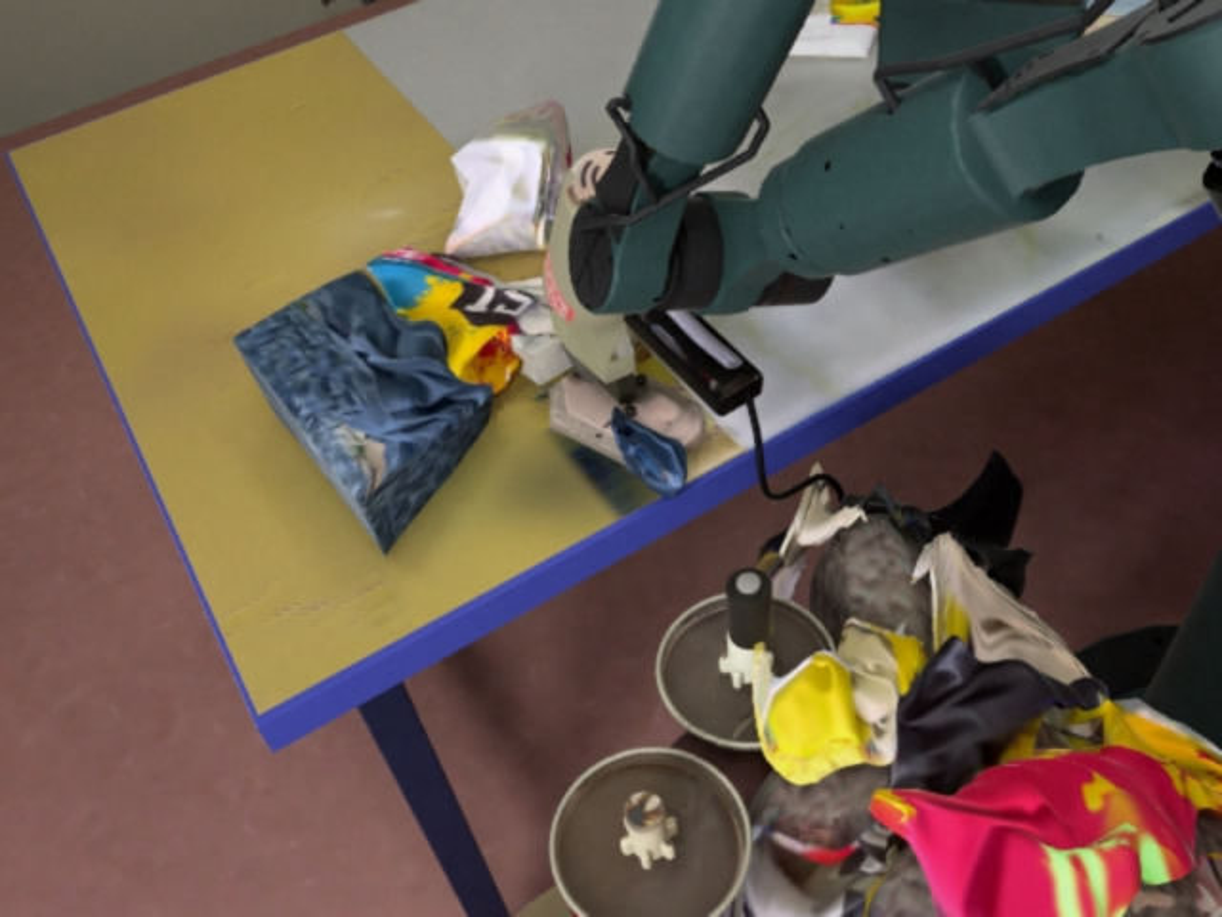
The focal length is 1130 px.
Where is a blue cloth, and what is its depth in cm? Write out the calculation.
Pixel: (646, 457)
Edges: (615, 438), (687, 476)
Span in pixels = √((687 − 615)² + (476 − 438)²) = 81 px
True span ≈ 5.9 cm
Depth = focal length × true span ÷ span in pixels = 1130 × 5.9 ÷ 81 = 82.3 cm
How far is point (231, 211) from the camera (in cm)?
115.4
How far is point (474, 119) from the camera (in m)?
1.222
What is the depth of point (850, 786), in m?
0.644
